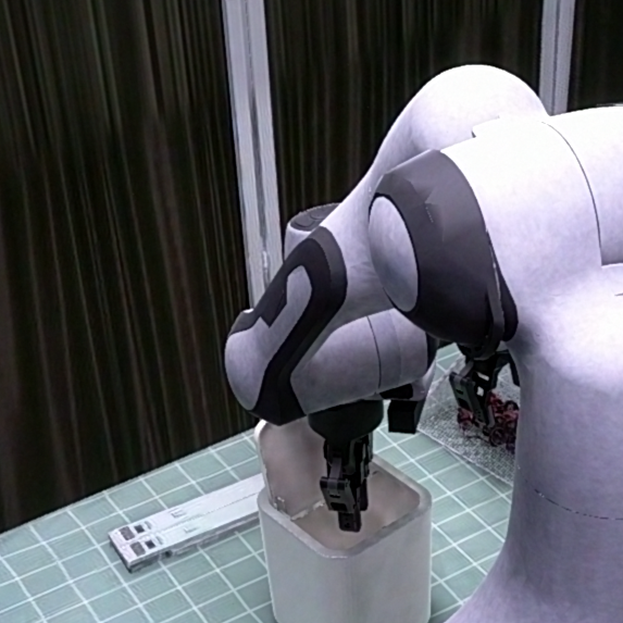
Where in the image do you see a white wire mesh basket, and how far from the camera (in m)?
(447, 374), 1.747 m

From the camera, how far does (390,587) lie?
4.565ft

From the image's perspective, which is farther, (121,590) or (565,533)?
(121,590)

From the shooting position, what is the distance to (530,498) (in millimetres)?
816

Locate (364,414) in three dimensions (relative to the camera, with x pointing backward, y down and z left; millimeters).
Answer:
(-1304, 96, -50)

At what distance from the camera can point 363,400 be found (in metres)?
1.30

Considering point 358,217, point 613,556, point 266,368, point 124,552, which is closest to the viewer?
point 613,556

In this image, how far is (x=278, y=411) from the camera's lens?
44.82 inches

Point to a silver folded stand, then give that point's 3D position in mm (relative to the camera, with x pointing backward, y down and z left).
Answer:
(186,531), at (-1598, 251, 143)

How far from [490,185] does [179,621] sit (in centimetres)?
86.9

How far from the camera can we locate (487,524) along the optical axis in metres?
1.60

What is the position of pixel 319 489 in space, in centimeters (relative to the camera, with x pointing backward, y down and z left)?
(-143.9, 18.4, -0.8)

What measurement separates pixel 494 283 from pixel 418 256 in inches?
1.72

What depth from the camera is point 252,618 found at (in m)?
1.50

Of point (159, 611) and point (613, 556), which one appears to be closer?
point (613, 556)

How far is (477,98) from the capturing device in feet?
2.83

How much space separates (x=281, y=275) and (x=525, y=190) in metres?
0.33

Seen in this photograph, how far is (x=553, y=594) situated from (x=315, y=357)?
0.36m

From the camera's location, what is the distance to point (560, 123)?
0.80 metres
